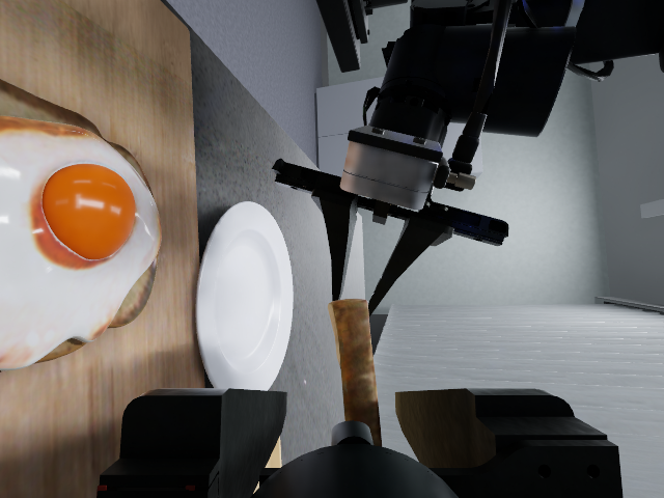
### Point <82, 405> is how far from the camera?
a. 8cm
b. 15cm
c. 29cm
b.

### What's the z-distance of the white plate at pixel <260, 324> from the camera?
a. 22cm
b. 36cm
b.

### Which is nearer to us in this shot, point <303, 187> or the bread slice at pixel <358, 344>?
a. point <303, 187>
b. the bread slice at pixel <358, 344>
b.

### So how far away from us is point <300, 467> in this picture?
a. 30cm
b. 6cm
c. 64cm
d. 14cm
b.

